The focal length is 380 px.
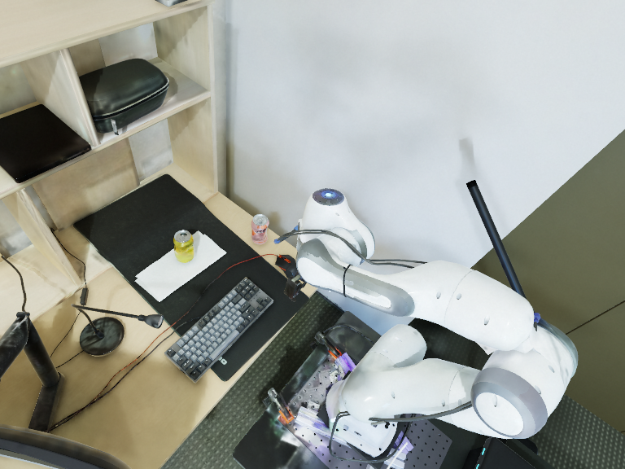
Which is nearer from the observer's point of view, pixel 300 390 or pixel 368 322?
pixel 300 390

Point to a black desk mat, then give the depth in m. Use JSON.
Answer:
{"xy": [149, 227], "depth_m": 1.391}

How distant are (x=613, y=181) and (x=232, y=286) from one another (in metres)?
1.425

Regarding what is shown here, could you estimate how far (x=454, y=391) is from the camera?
68.4 centimetres

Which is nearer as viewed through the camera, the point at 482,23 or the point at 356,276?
the point at 356,276

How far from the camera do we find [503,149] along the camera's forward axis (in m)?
1.125

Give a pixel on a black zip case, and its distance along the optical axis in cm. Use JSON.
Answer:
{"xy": [144, 91], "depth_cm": 99.6}

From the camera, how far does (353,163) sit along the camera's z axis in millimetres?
1502

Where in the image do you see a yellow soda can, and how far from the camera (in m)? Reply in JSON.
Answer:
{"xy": [184, 250], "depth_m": 1.287}

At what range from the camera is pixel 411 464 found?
1.117 meters

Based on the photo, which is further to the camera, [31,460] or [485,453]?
[485,453]

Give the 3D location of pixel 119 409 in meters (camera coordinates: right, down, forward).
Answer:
(-0.538, 0.488, 1.053)

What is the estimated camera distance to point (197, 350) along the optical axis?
116.2 centimetres

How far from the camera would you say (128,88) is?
963mm

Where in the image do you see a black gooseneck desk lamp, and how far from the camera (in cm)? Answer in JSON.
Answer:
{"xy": [98, 340], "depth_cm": 113.2}

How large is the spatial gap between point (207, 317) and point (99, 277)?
0.400 metres

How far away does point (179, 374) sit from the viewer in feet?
3.729

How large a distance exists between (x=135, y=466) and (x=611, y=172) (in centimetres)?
178.2

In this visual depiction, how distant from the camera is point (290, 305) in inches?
52.49

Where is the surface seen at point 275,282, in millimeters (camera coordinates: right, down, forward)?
(-136, 174, 1378)

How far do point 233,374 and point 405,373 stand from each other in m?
0.603
